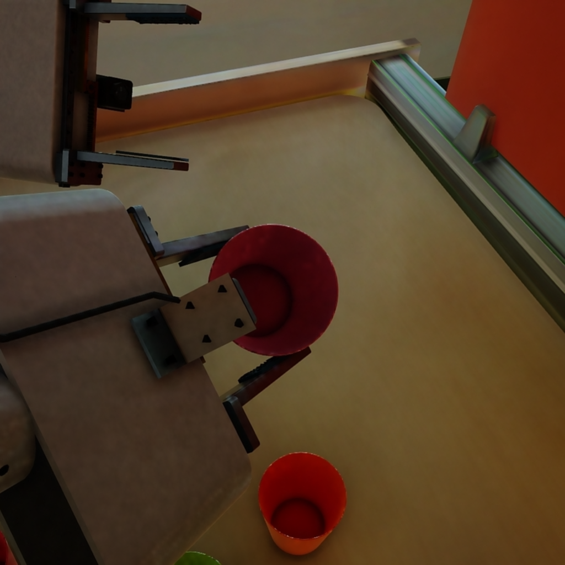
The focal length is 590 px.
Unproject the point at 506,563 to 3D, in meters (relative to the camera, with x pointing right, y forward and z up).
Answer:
(0.210, 0.551, -0.263)

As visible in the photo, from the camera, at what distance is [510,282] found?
2.555ft

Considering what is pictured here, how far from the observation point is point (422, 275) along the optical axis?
0.78 m

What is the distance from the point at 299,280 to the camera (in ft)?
1.30

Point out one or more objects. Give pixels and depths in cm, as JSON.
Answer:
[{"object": "orange-red plastic cup", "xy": [310, 514], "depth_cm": 57.2}]

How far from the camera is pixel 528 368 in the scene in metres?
0.69

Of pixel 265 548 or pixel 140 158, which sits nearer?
pixel 140 158

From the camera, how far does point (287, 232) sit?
13.70 inches

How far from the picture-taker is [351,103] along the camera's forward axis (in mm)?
1040

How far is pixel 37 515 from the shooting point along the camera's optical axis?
207 mm

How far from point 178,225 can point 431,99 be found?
470 mm

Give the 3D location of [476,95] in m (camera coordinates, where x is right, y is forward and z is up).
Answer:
(0.281, 0.848, 0.271)

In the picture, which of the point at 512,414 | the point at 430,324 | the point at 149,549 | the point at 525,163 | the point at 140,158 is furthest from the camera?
the point at 525,163

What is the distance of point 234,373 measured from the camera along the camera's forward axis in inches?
26.56

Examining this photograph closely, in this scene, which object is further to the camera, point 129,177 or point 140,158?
point 129,177

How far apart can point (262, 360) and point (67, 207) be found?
465 millimetres

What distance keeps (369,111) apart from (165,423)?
0.89 meters

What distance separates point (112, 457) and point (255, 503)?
1.314 ft
